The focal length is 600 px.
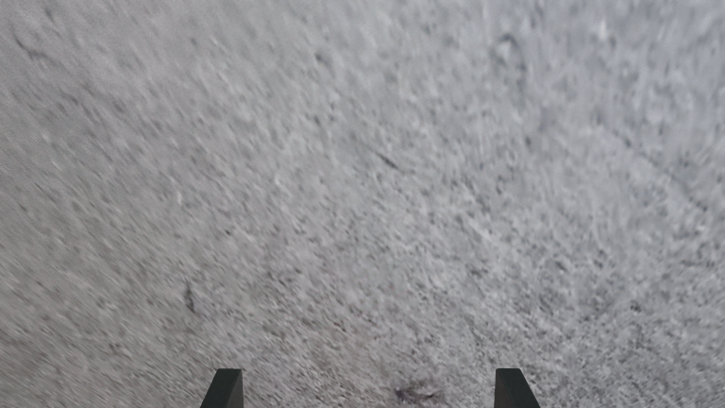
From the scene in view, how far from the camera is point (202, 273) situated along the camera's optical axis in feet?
1.671

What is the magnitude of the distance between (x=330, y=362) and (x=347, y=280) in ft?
0.286

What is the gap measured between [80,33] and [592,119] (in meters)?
0.365

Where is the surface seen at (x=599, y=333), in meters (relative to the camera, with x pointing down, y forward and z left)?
(0.093, 0.430, -0.171)

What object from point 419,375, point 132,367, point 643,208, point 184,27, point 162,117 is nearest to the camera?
point 643,208

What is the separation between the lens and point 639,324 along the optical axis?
16.45 inches

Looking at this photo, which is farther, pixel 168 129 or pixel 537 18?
pixel 168 129

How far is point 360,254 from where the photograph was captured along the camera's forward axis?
0.458 meters

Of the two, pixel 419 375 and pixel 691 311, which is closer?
pixel 691 311

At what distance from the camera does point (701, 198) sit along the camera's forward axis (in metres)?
0.370

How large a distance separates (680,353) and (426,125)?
0.240 m

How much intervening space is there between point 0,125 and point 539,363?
0.479 meters

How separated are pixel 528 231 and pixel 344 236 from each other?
13.5 cm

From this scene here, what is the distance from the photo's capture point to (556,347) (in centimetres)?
44.5

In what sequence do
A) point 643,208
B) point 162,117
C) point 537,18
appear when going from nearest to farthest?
point 537,18 < point 643,208 < point 162,117

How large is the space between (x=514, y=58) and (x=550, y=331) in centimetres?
20.4

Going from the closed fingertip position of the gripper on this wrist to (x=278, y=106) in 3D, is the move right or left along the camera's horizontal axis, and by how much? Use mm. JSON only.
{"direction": "left", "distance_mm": 62}

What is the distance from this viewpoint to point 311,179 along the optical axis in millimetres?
441

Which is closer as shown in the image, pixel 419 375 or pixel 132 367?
pixel 419 375

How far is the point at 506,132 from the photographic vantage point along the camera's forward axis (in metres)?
0.385

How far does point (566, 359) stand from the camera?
44.7cm

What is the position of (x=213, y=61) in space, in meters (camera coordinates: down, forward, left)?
(-0.100, 0.422, 0.105)

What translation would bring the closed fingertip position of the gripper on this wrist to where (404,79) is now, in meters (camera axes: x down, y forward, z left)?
(-0.144, 0.174, -0.025)

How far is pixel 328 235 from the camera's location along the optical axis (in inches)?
18.05

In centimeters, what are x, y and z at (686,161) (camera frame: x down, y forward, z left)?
(-2.6, 36.3, -19.7)

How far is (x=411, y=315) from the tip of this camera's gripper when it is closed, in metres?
0.260

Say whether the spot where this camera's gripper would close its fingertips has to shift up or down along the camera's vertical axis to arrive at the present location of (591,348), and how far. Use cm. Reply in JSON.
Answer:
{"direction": "down", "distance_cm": 4.3}
